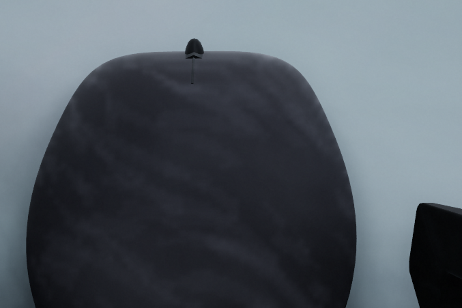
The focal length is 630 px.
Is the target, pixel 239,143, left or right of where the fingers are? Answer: Right, that's it.
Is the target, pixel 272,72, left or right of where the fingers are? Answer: Right, that's it.
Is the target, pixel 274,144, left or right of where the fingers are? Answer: Right, that's it.
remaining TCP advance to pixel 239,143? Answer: Still 1.0 cm.
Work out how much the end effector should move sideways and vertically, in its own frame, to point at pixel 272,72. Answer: It's 2.2 cm right and 1.8 cm up in the gripper's frame.
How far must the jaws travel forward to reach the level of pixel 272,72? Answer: Approx. 4.6 cm.
